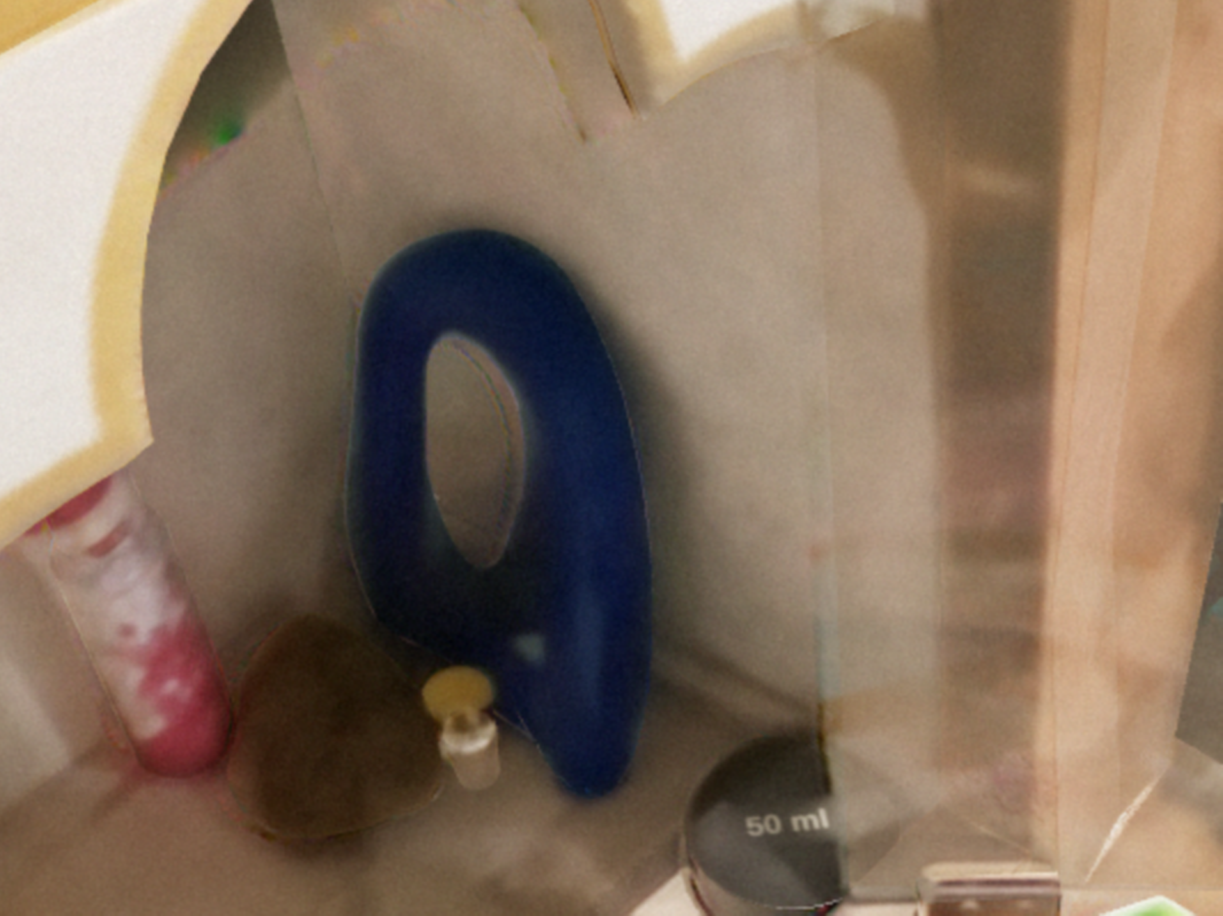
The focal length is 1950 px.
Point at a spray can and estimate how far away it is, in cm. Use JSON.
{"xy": [193, 719], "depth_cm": 73.7}
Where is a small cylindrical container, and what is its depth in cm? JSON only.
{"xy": [473, 754], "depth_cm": 71.3}
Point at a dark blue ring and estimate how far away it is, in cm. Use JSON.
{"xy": [583, 717], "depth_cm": 71.5}
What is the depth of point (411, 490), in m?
0.76
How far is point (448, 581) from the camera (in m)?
0.76
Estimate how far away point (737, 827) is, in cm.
67.1
